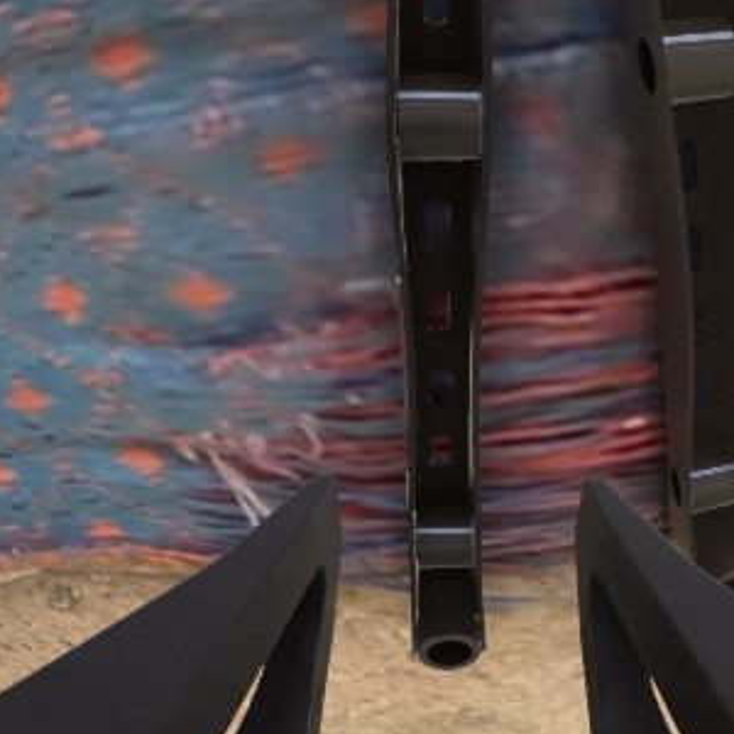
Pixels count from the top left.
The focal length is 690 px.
So how far away from us is the black crossbar seen at <429, 62> in this picture? No need to be exact. Answer in a sentence.
From the look of it, the black crossbar seen at <429, 62> is 14cm from the camera.
Checking: how far is the point at <715, 113> from my camera right now? No need to be exact. Answer in a sentence.
The camera is separated from the point at <715, 113> by 14cm.
Distance of the point at <302, 632> from camera < 20cm? (yes/no)
yes
Compared with the point at <607, 488>, is the point at <424, 336> farther from the camera? (yes/no)
yes
Which is closer: the point at <461, 6>, the point at <245, 541>? Answer in a sentence.
Measured from the camera, the closer of the point at <461, 6> and the point at <245, 541> is the point at <245, 541>.
